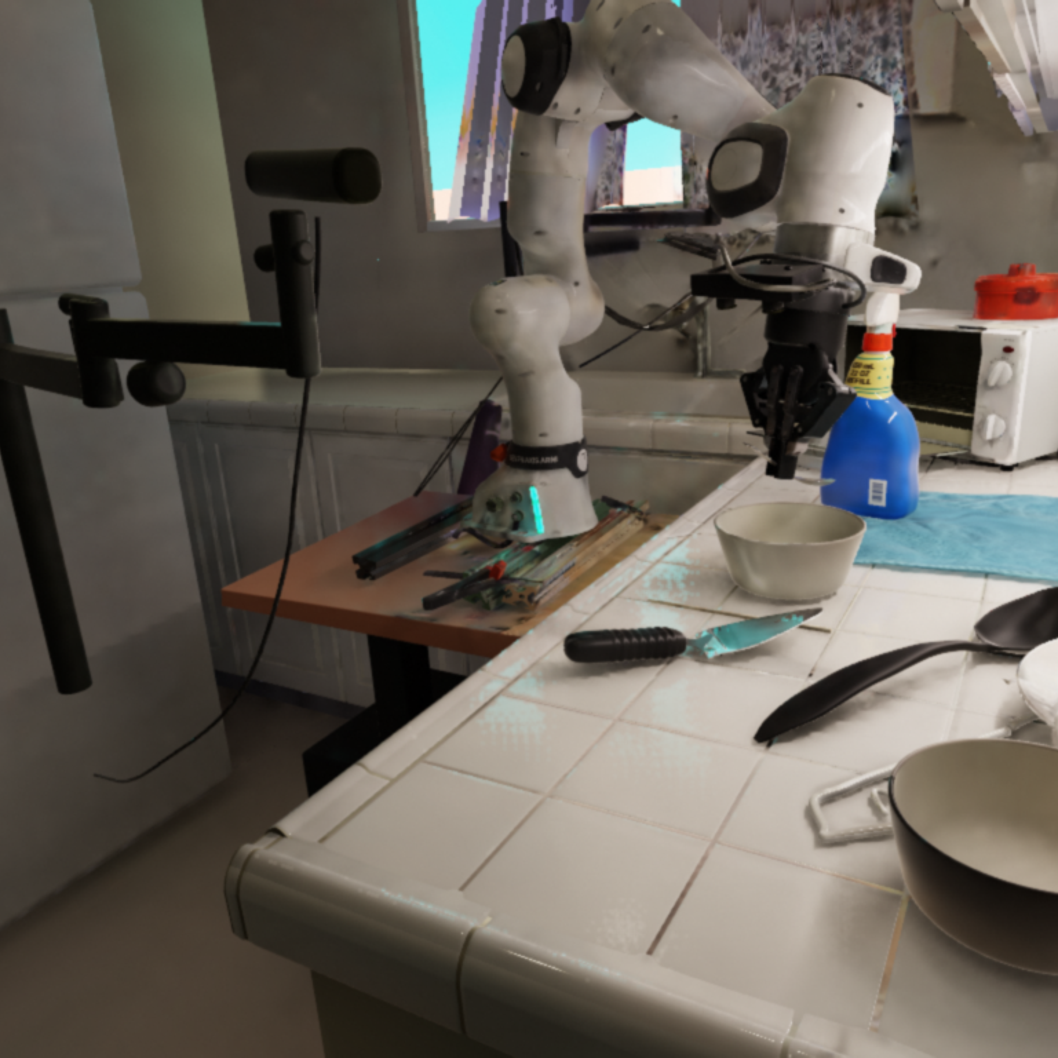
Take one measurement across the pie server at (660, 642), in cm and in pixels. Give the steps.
Actual span ≈ 19.2 cm
Edges: (565, 652), (790, 630)
Span in the image = √((790 − 565)² + (652 − 630)²) = 226 px
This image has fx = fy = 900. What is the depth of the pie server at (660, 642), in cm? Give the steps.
Distance from the camera = focal length × actual span ÷ span in the image = 900 × 19.2 ÷ 226 = 76.5 cm
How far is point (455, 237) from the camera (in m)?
2.601
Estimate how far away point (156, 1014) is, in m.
1.613
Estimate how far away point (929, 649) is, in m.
0.686
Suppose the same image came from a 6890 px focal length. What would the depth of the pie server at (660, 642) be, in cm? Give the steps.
Distance from the camera = focal length × actual span ÷ span in the image = 6890 × 19.2 ÷ 226 = 585.3 cm
